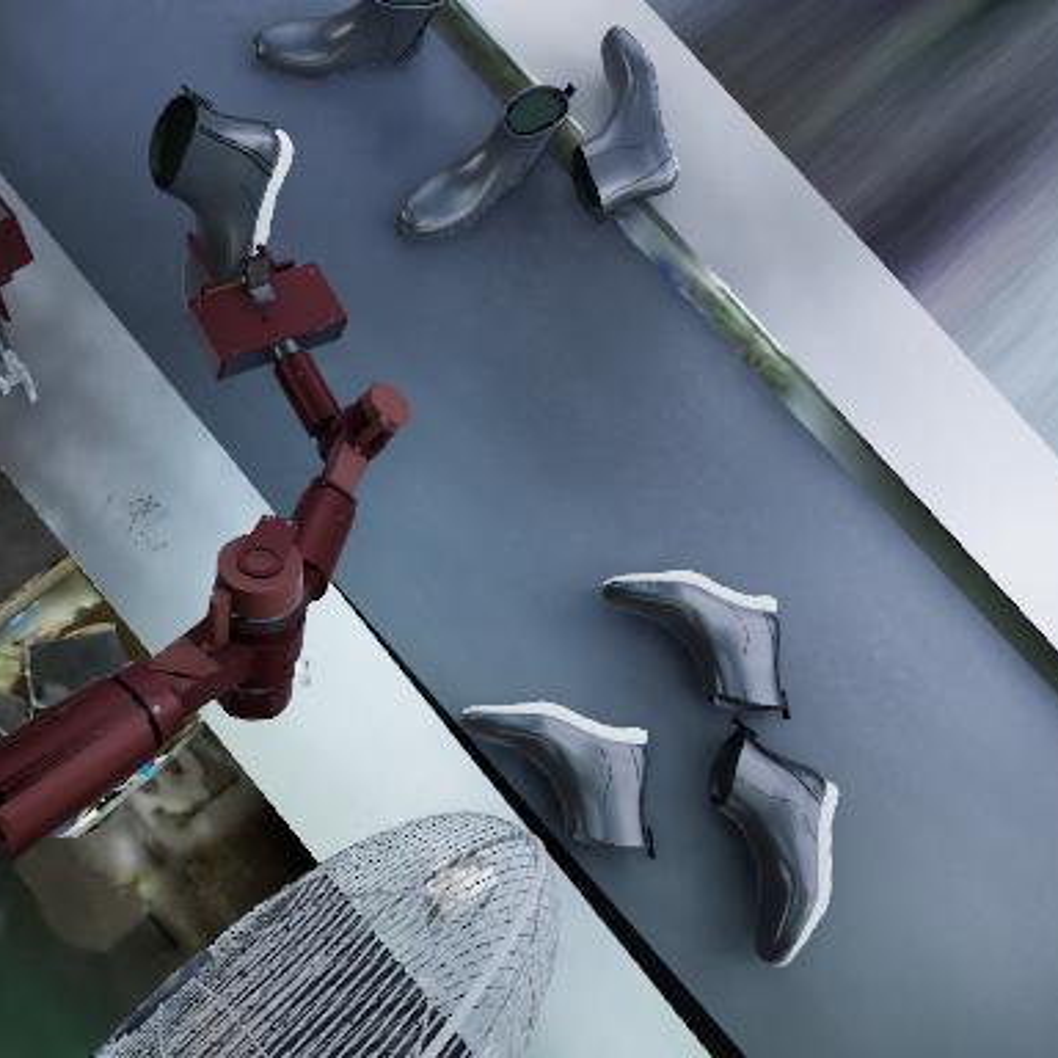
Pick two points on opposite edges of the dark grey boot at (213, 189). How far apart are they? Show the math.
True span ≈ 14.7 cm
Endpoints: (149, 160), (272, 216)
Span in the image = √((272 − 149)² + (216 − 160)²) = 135 px
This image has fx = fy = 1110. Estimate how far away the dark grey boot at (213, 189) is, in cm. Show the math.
Distance from the camera = focal length × true span / span in the image = 1110 × 14.7 / 135 = 120.9 cm
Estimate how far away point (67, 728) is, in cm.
75.1
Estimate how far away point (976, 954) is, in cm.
141.2
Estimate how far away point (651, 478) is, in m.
1.510
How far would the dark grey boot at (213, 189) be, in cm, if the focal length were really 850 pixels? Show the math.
Distance from the camera = focal length × true span / span in the image = 850 × 14.7 / 135 = 92.6 cm
